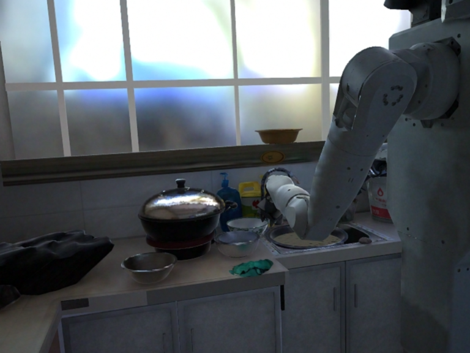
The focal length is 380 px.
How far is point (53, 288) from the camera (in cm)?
123.4
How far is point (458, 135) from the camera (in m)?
0.73
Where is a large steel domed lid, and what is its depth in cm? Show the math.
Pixel: (161, 206)
Edge pixels: (145, 200), (222, 200)
Size in the image = 222 − 145 = 77 px
True size ≈ 30.1 cm
Depth = focal length × true size / size in the image = 380 × 30.1 / 77 = 148.5 cm
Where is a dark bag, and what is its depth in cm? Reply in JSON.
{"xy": [38, 258], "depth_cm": 122.3}
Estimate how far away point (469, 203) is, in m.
0.72
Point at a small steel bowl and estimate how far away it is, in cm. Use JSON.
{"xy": [145, 263], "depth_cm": 136.2}
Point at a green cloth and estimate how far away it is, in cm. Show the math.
Pixel: (251, 266)
Edge pixels: (229, 271), (271, 266)
Size in the image = √((271 − 229)² + (271 − 266)²) = 42 px
True size ≈ 15.3 cm
Depth = focal length × true size / size in the image = 380 × 15.3 / 42 = 138.4 cm
